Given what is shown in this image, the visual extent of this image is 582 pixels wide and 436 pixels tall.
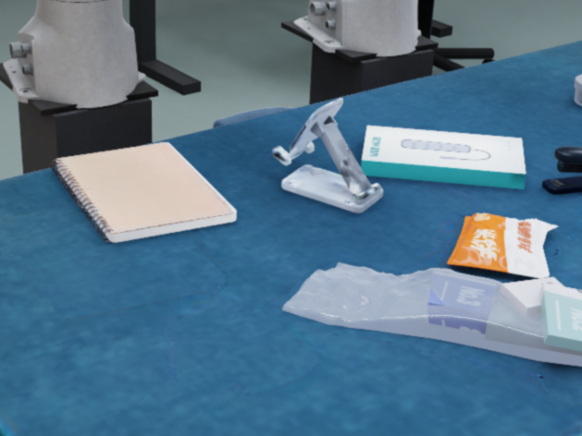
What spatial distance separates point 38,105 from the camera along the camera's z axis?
4.822ft

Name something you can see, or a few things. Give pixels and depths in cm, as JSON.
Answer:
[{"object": "black stapler", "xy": [567, 160], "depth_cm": 128.5}, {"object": "beige notebook", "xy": [140, 209], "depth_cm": 119.4}, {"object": "white box", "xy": [483, 157], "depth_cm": 134.1}, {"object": "clear plastic bag", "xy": [405, 307], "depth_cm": 102.7}]

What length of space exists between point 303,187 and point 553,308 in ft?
1.225

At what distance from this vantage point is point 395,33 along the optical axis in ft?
5.674

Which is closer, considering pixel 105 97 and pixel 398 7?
pixel 105 97

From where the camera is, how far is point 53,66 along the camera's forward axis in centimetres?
147.0

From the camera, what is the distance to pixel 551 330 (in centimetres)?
96.2

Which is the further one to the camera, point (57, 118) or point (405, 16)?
point (405, 16)

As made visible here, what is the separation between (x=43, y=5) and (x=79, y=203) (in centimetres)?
37.0

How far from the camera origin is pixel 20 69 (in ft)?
5.189

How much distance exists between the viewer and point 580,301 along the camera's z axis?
1001mm

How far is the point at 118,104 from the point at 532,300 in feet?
2.328

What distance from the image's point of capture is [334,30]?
69.47 inches

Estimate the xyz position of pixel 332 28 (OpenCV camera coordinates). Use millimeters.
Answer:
(66, -300, 1761)

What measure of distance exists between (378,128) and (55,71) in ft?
1.424

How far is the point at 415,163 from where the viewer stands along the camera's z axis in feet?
4.314

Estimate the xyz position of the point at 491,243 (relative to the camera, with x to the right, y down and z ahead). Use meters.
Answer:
(0.205, 0.026, 1.136)

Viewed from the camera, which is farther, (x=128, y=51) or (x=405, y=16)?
(x=405, y=16)
